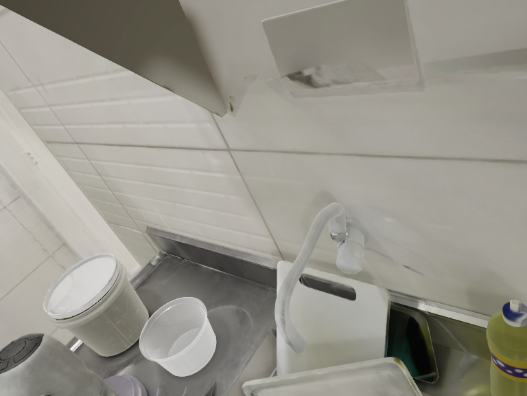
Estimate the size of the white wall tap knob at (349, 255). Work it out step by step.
Actual size: about 4.9 cm
Opposite edges: (349, 241), (349, 274)
Size in the image = 274 - 241 = 33 px
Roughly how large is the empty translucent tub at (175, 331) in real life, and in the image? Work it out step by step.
Actual size: about 16.6 cm
Opposite edges: (151, 316), (213, 353)
Size in the image = sqrt((213 - 151)^2 + (353 - 316)^2) = 72 px
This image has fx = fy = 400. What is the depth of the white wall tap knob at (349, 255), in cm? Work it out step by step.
Depth = focal length * actual size / size in the image = 400 * 4.9 / 33 = 59.4 cm
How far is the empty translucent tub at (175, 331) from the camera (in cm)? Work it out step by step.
Depth = focal length * actual size / size in the image = 400 * 16.6 / 72 = 92.2 cm
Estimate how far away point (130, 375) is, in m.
0.92
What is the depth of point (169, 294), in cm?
109.3
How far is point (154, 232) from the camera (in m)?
1.20
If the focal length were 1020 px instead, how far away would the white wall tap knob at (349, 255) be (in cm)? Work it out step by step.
Depth = focal length * actual size / size in the image = 1020 * 4.9 / 33 = 151.5 cm
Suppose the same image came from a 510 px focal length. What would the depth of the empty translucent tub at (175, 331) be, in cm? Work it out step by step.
Depth = focal length * actual size / size in the image = 510 * 16.6 / 72 = 117.6 cm
